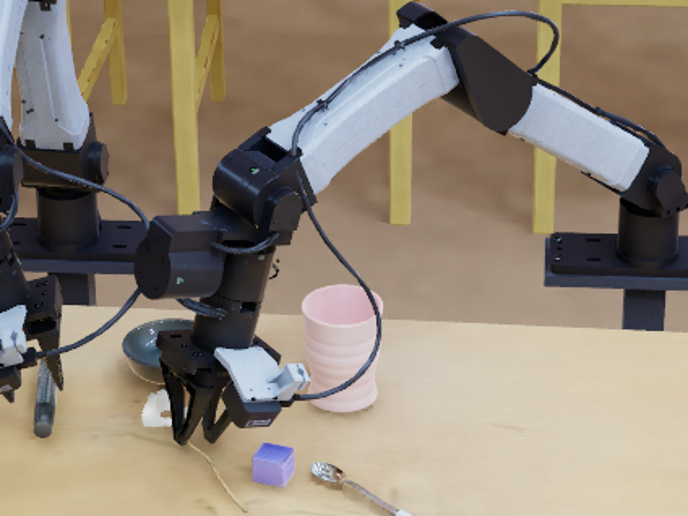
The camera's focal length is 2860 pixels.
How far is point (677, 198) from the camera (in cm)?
287.7
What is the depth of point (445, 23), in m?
2.681
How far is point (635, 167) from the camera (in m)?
2.828
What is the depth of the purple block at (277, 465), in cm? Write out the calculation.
True size ≈ 4.0 cm
Opposite edges: (251, 460), (293, 469)
Apparent size = √((293 − 251)² + (469 − 460)²) = 43 px
Distance = focal length × true size ÷ apparent size = 2860 × 4.0 ÷ 43 = 266.0 cm
